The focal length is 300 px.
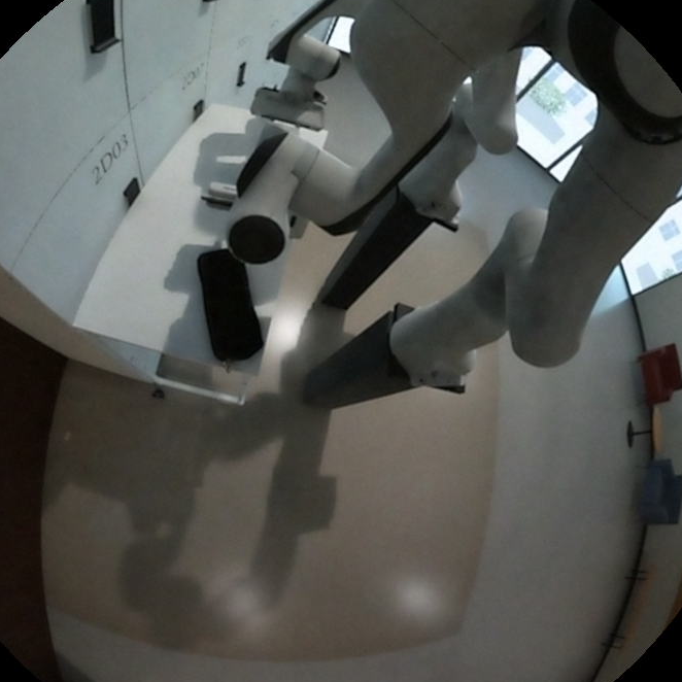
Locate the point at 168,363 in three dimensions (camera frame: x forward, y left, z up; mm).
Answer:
(1144, 737, -91)

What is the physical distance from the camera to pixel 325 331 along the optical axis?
1.443 metres

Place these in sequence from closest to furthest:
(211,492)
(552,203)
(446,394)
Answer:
(552,203) < (211,492) < (446,394)

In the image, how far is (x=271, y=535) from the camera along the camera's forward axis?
3.542 ft

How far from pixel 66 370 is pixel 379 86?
150.6cm

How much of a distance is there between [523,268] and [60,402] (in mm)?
1610

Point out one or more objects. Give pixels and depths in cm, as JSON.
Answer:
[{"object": "black pencil case", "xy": [231, 278], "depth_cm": 51.4}]

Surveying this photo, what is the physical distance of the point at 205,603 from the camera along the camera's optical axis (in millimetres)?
866

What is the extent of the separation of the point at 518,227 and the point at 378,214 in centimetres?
63.5

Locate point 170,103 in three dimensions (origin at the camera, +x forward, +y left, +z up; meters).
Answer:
(0.487, 0.401, 0.581)

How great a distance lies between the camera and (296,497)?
1.170 m

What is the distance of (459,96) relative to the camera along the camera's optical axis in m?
0.537

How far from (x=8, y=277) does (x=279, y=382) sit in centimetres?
111.5

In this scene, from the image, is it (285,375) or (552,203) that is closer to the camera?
(552,203)

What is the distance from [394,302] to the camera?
1639 mm

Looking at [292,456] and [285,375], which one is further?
[285,375]

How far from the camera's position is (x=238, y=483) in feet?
3.625

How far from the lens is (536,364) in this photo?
1.055 feet
